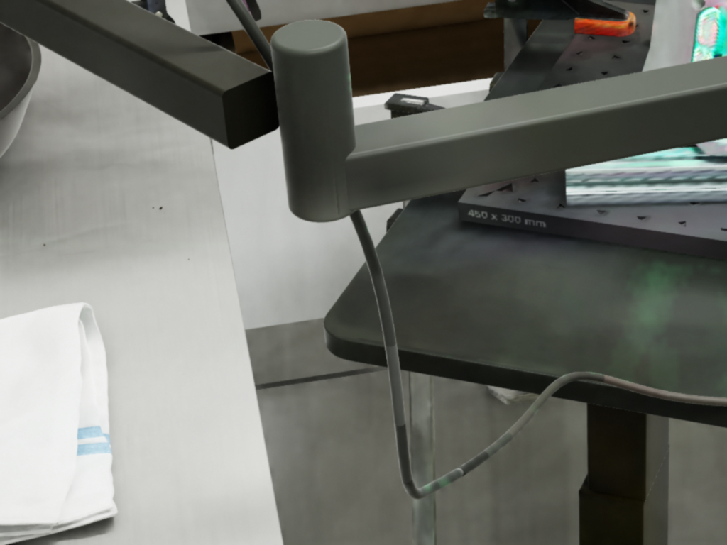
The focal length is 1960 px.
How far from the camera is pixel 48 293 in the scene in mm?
1251

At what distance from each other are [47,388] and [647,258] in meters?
0.360

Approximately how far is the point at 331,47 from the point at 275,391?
51.17 inches

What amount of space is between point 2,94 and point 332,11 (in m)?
0.318

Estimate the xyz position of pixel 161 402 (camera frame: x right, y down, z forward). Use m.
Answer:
(-0.118, 0.076, 1.141)

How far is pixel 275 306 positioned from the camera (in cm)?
160.6

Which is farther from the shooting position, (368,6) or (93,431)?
(368,6)

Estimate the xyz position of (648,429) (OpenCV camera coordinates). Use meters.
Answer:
(0.206, 0.114, 1.420)

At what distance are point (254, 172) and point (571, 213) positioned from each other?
0.409 m

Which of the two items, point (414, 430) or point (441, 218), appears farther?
point (414, 430)

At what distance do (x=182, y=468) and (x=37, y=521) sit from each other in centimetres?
9.5

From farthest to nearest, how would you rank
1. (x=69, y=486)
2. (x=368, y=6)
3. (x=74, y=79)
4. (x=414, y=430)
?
(x=368, y=6) > (x=74, y=79) > (x=414, y=430) > (x=69, y=486)

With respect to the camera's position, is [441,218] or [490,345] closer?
[490,345]

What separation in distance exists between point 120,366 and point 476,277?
22.0 centimetres

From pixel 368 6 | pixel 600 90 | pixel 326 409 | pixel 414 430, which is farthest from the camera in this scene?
pixel 326 409

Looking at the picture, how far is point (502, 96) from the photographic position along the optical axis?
1.353 m

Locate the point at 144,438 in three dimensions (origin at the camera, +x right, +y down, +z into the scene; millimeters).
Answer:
(-124, 94, 1114)

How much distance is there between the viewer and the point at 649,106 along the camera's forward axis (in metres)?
0.641

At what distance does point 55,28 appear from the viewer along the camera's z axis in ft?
2.257

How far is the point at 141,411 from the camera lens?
113.5cm

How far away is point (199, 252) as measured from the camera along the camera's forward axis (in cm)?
127.8

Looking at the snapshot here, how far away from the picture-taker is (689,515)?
2.051 m

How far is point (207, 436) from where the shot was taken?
1.110 meters
